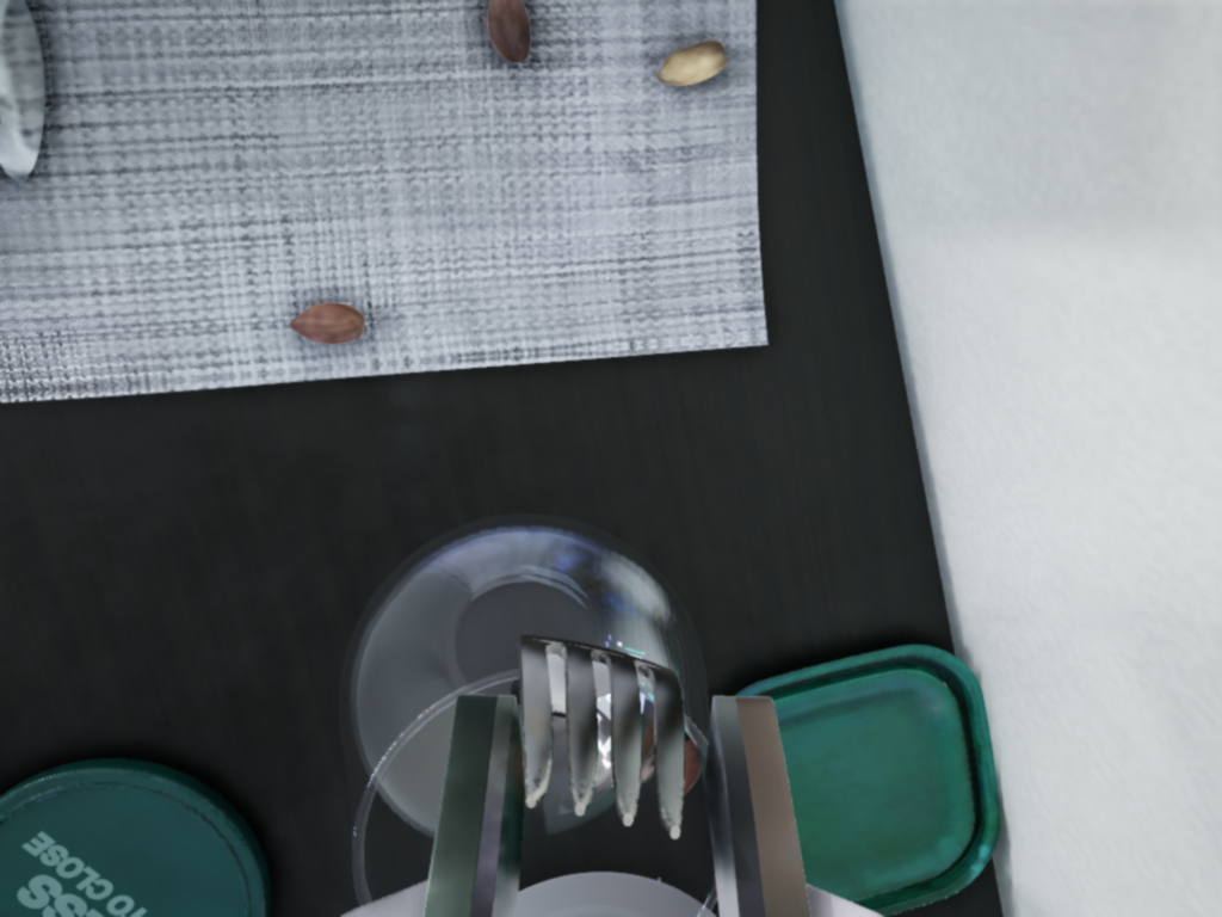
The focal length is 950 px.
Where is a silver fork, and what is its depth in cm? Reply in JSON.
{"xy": [560, 674], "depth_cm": 15.4}
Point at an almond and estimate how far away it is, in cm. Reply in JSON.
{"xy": [322, 318], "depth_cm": 24.7}
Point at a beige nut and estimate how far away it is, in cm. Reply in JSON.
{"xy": [698, 67], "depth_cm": 25.1}
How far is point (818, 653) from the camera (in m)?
0.292
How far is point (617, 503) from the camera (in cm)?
27.5
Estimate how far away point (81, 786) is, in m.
0.258
